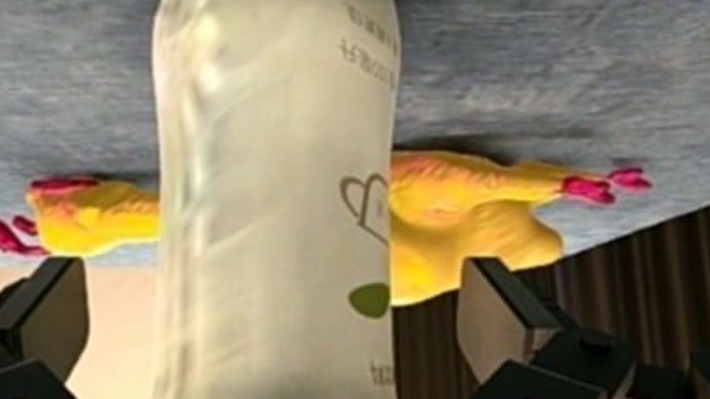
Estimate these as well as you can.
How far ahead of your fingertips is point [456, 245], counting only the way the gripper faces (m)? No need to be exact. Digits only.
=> 0.12
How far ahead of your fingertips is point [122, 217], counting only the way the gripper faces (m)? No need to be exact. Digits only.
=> 0.17
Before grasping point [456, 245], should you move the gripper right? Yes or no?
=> yes
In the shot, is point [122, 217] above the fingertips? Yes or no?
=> yes
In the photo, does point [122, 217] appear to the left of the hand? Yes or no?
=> yes
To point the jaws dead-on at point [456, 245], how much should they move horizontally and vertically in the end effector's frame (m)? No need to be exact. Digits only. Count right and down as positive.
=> 0.08, 0.03
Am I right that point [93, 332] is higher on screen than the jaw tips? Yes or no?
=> no
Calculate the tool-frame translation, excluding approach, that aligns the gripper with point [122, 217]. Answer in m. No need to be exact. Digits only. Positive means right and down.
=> -0.08, 0.04
